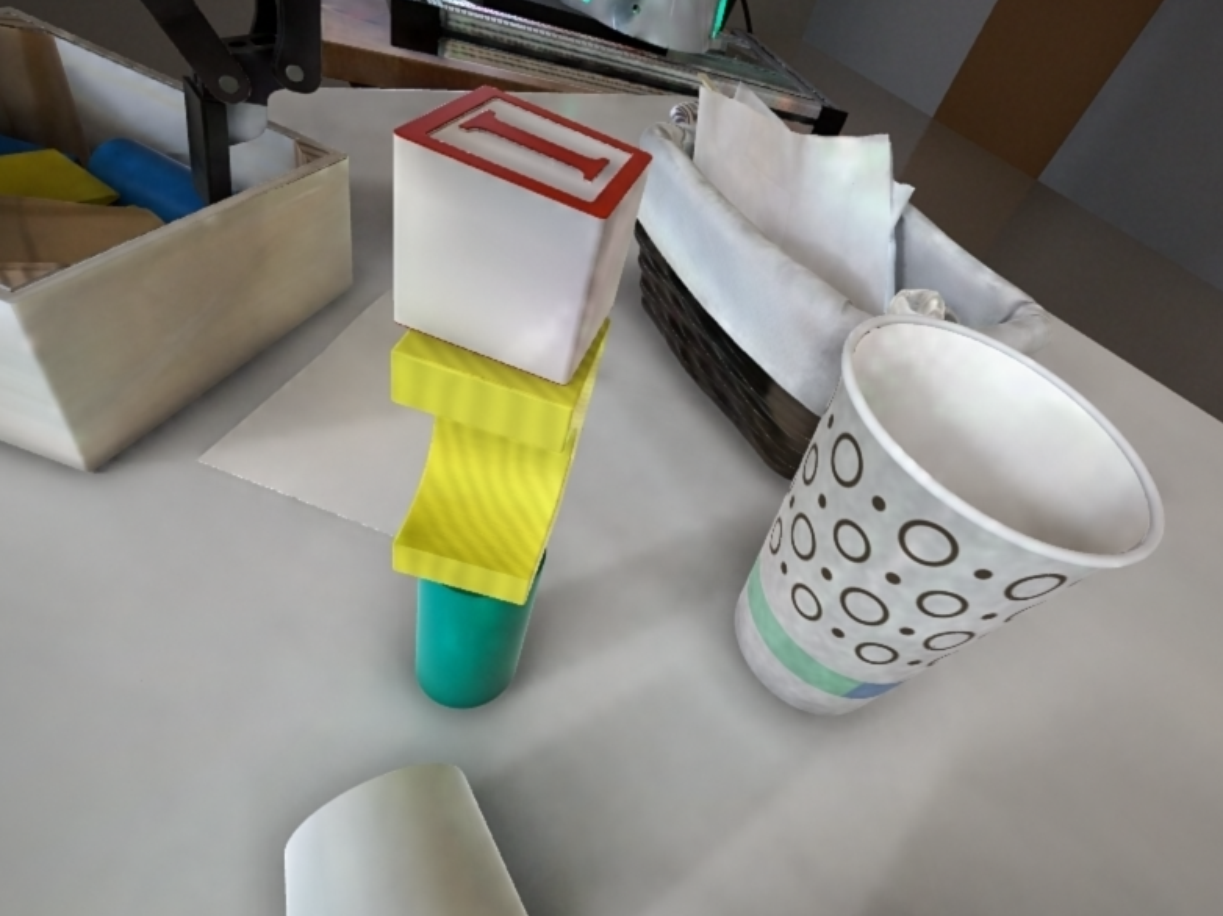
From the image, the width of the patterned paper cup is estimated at 8.0 cm.
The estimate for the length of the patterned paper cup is 11.4 cm.
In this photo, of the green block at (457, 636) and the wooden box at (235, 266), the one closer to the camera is the green block.
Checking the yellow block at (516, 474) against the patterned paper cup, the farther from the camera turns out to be the patterned paper cup.
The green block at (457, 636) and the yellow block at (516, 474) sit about 4.5 cm from each other.
